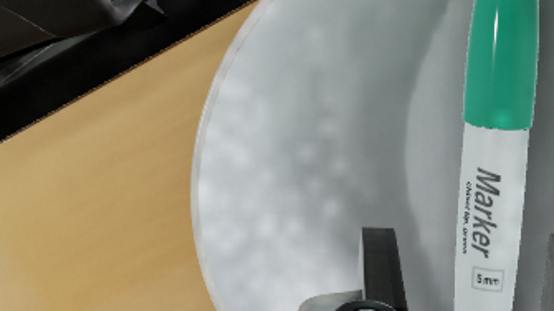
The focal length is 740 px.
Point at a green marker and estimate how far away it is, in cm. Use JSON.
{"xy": [490, 245], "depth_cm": 23.9}
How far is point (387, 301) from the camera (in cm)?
13.0
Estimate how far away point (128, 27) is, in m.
0.597
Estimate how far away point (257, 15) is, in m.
0.188
